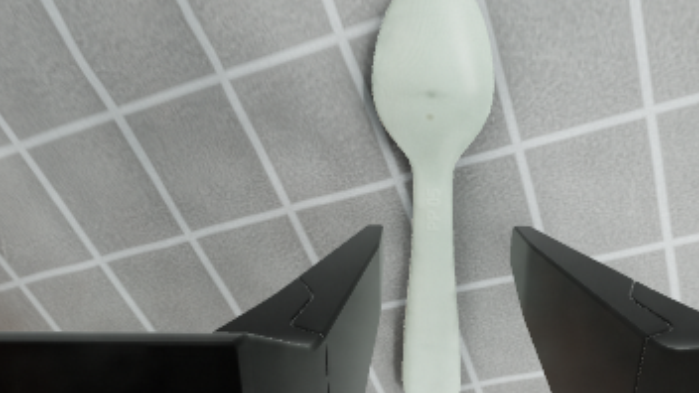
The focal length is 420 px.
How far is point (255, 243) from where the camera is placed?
0.159 metres

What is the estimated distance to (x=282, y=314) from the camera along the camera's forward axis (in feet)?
0.213

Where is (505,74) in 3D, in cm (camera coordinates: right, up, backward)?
(4.5, 3.5, -11.2)

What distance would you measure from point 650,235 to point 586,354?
3.35 inches

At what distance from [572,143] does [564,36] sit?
0.032 m

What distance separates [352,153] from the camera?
134 mm

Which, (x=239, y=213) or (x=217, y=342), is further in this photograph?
(x=239, y=213)

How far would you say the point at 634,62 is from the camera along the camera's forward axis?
10.4cm

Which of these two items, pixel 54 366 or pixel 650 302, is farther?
pixel 650 302

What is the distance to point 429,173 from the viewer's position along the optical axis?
0.126 meters

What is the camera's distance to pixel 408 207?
0.459 ft

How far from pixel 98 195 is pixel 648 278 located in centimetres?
19.1

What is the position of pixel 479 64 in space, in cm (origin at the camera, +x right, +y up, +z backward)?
(3.4, 3.4, -10.2)

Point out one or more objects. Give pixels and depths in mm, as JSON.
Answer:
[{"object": "green spoon", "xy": [423, 30], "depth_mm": 101}]

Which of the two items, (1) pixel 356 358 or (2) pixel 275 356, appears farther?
(1) pixel 356 358

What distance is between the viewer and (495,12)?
105mm

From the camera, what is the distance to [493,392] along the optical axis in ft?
0.573

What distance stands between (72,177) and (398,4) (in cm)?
12.7
